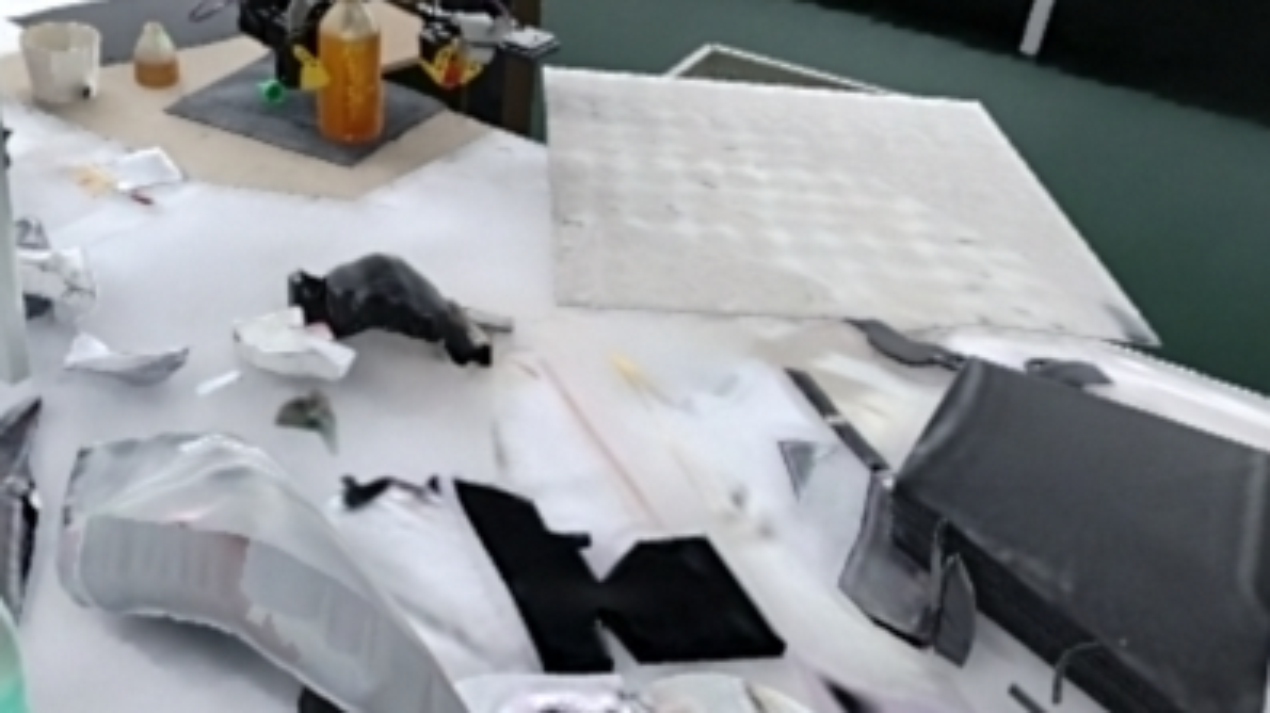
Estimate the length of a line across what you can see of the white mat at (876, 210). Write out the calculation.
Actual size: about 75.1 cm
Opposite edges: (550, 186), (1071, 225)
Apparent size = sqrt((1071 - 550)^2 + (225 - 186)^2) = 522 px
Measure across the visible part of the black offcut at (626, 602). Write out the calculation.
Actual size: about 25.7 cm
Opposite edges: (499, 574), (786, 639)
Apparent size = sqrt((786 - 499)^2 + (639 - 574)^2) = 294 px
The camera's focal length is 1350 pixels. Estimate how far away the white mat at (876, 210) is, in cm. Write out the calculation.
Distance from the camera = focal length * actual size / apparent size = 1350 * 75.1 / 522 = 194.2 cm
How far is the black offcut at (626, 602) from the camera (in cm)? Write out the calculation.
Distance from the camera = focal length * actual size / apparent size = 1350 * 25.7 / 294 = 118.0 cm
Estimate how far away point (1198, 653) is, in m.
1.110
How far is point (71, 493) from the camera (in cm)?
116.5
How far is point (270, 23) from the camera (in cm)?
194.3
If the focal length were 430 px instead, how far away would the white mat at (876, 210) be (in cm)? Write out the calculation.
Distance from the camera = focal length * actual size / apparent size = 430 * 75.1 / 522 = 61.9 cm
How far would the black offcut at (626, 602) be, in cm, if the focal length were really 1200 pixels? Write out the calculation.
Distance from the camera = focal length * actual size / apparent size = 1200 * 25.7 / 294 = 104.9 cm
